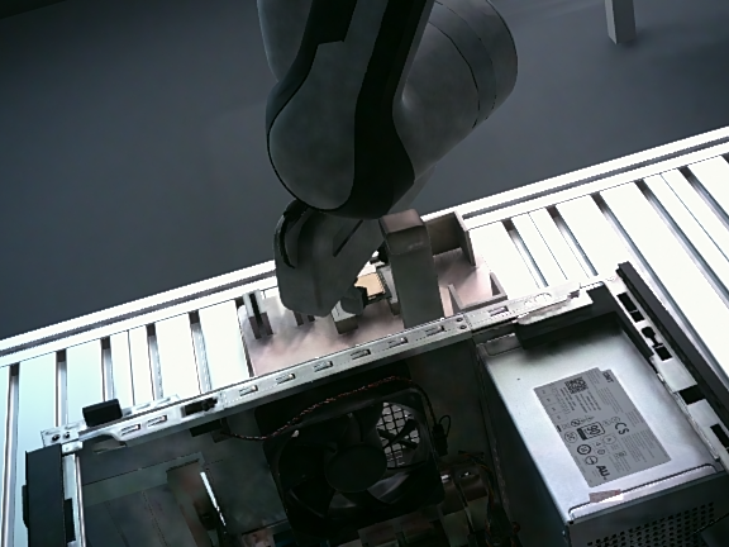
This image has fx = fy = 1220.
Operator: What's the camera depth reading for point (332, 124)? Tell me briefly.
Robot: I'd say 0.687 m.
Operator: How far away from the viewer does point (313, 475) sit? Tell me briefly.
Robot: It's 0.698 m away.
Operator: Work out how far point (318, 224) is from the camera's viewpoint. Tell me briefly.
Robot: Somewhere near 0.842 m.
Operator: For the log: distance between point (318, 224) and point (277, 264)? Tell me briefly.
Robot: Best guess: 0.043 m.
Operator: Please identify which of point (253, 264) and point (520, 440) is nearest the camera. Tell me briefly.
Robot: Point (520, 440) is nearer the lens.
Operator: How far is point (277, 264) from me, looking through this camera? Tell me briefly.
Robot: Looks like 0.858 m.
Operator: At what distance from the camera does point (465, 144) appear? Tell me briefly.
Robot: Roughly 2.667 m.
